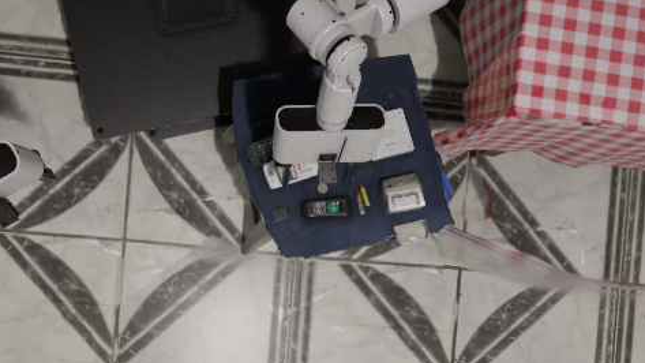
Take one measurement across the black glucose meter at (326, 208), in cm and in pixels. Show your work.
True size ~ 9.7 cm
Endpoints: (300, 208), (351, 208)
Size in the image = 351 - 300 = 51 px
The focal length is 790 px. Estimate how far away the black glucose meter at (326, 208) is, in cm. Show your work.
Depth = focal length * true size / size in the image = 790 * 9.7 / 51 = 150.3 cm
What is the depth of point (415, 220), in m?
1.52
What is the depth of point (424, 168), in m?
1.53
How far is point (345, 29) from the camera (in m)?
1.01
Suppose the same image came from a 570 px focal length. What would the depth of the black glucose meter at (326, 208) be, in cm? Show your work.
Depth = focal length * true size / size in the image = 570 * 9.7 / 51 = 108.4 cm
